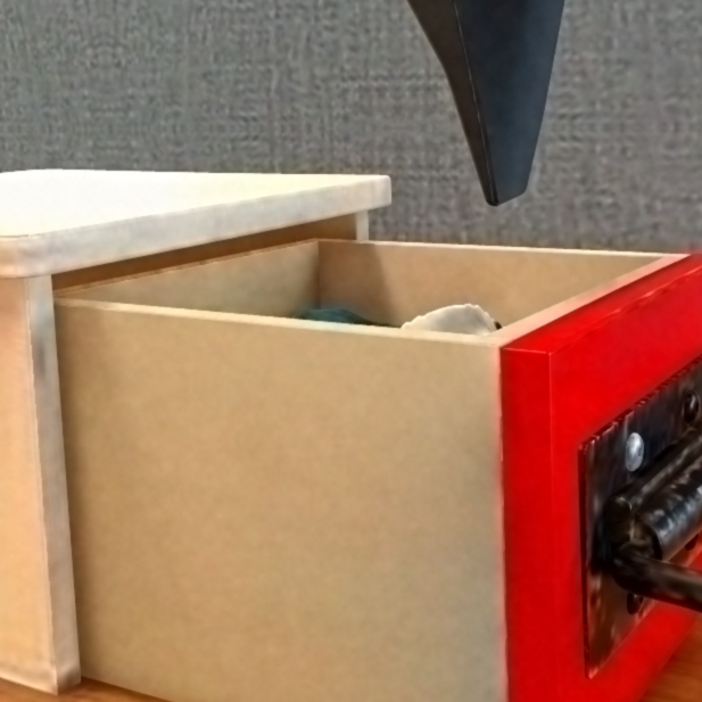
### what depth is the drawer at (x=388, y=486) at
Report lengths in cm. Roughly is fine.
23

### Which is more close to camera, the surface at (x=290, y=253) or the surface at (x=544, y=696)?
surface at (x=544, y=696)

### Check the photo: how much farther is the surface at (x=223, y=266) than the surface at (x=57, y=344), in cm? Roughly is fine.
6

